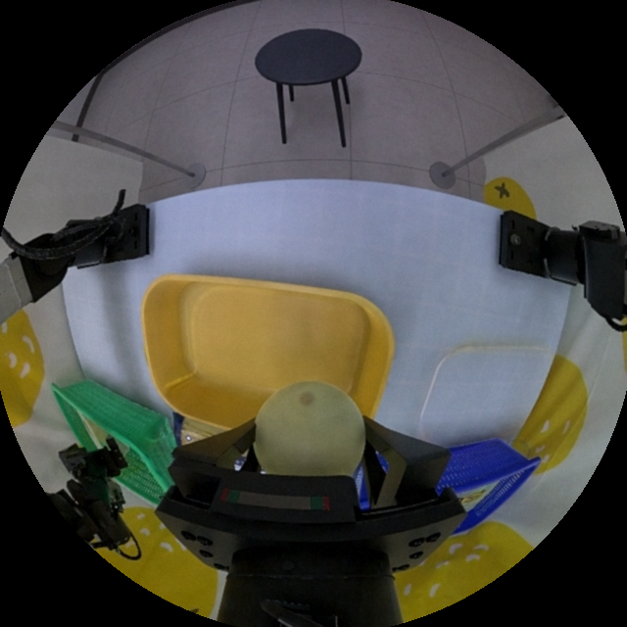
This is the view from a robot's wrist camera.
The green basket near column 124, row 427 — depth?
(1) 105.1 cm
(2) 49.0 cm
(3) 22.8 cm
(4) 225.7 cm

3

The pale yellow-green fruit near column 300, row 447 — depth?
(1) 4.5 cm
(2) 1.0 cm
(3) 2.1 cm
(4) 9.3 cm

4

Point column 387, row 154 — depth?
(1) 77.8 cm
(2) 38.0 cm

1

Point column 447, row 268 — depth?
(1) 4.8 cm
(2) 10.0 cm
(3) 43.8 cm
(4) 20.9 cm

4

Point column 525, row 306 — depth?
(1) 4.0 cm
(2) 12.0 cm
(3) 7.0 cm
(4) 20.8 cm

4

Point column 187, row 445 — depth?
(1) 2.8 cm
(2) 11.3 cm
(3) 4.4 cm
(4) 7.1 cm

4

